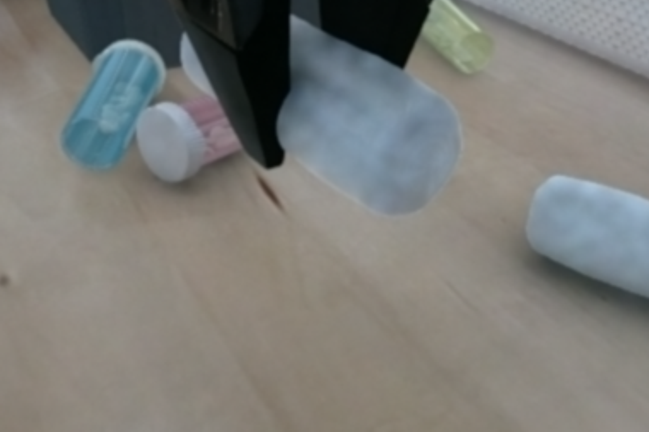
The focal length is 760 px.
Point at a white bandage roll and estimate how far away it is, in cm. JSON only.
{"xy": [345, 134], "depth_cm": 14.0}
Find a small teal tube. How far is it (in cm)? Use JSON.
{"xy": [87, 135], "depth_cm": 26.6}
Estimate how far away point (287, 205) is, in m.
0.261
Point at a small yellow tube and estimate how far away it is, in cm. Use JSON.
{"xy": [451, 29], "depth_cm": 37.3}
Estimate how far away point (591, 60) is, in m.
0.404
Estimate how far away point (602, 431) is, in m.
0.180
